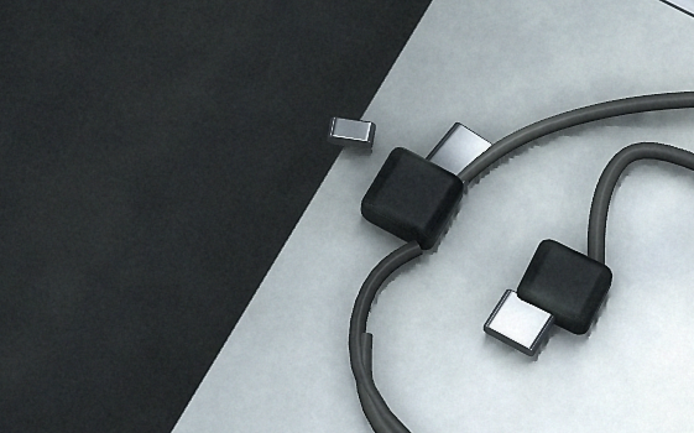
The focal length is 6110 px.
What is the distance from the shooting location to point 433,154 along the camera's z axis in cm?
150.0

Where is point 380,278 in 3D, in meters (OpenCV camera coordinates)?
(0.008, 0.015, 1.487)

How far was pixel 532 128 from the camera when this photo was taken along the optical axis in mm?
1501

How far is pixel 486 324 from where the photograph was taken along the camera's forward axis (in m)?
1.480

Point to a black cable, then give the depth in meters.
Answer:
(415, 209), 1.488 meters

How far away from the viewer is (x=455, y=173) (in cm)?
149.8

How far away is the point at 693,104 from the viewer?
150.1 cm

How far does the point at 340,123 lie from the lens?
150.1 centimetres

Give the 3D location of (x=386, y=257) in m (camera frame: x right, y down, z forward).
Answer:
(0.010, 0.010, 1.488)

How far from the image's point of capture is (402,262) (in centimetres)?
148.9

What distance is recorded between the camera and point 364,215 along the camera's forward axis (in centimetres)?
149.4
